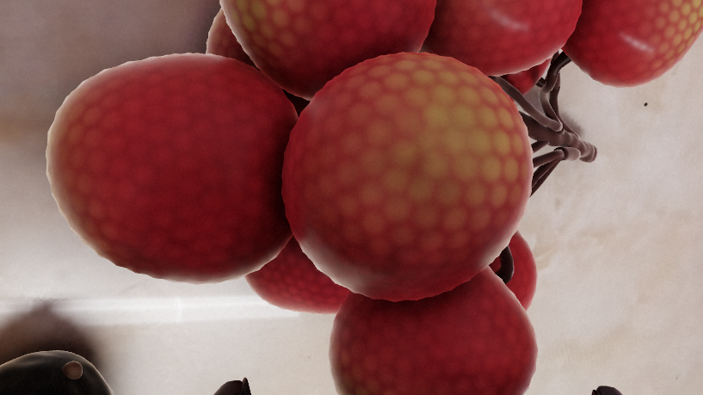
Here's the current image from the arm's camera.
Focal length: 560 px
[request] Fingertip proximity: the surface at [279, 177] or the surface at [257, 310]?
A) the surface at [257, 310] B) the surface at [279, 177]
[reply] B
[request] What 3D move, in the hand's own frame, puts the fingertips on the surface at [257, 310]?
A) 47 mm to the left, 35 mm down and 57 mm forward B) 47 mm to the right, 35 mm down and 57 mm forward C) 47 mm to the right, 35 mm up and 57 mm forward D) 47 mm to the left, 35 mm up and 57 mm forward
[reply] A
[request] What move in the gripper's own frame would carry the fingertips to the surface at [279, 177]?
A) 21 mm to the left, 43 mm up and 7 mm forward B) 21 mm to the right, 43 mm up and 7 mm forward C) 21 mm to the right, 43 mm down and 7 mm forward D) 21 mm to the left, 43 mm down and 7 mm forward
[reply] A
